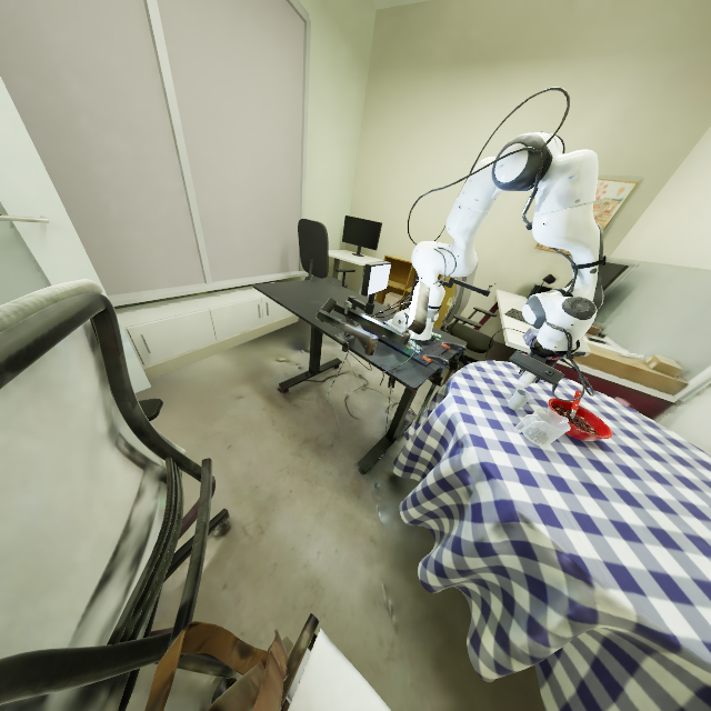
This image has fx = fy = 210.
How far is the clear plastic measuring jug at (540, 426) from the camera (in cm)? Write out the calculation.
Physical span ~ 11.2 cm
Edge pixels: (525, 437), (558, 415)
Span in the image = sqrt((558 - 525)**2 + (437 - 415)**2) = 40 px
Distance = focal length * physical span / span in the image = 210 * 11.2 / 40 = 58.8 cm
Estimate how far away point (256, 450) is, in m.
1.202
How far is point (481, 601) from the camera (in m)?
0.610
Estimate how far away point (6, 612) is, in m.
0.233
